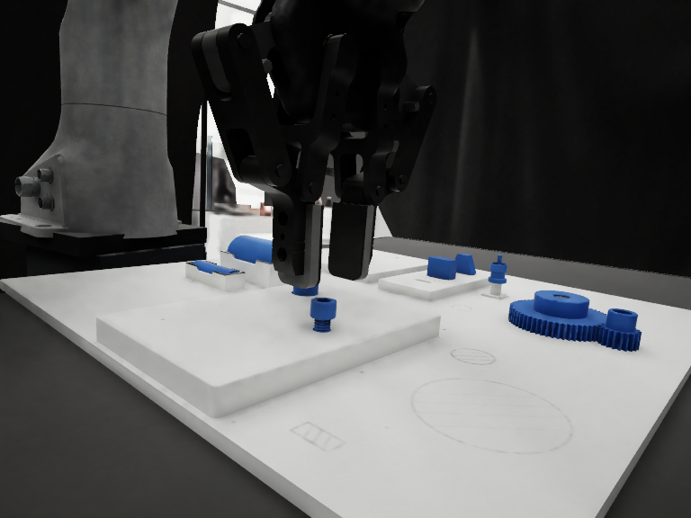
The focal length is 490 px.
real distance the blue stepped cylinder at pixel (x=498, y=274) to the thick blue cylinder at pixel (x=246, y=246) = 20.2 centimeters
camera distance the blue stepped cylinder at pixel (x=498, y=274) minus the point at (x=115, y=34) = -11.5 centimeters
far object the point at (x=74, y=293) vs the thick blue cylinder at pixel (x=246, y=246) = the thick blue cylinder at pixel (x=246, y=246)
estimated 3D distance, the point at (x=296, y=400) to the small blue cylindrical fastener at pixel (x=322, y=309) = 5.1 centimeters
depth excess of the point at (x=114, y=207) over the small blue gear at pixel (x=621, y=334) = 24.8 centimeters
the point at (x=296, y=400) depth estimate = 19.4 centimeters
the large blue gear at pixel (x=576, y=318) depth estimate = 30.6 centimeters
